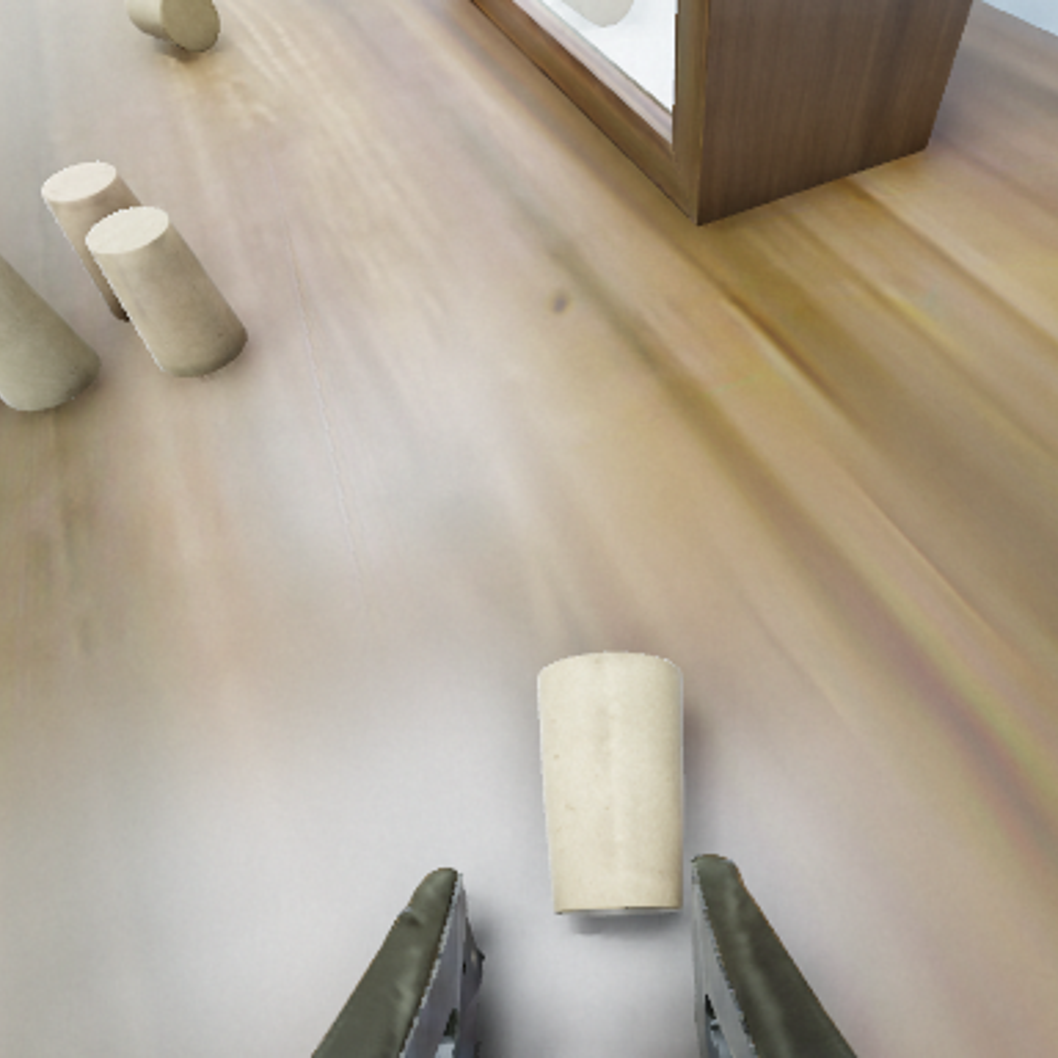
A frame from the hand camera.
The z-distance from the camera to the tan cork @ (593, 852) is 0.087 m.
The z-distance from the camera to the pale cork @ (23, 320) is 0.149 m.
A grasp on the tan cork @ (593, 852) requires a jaw opening of about 0.018 m.
Measured along its longest side, the tan cork @ (593, 852) is about 0.031 m.
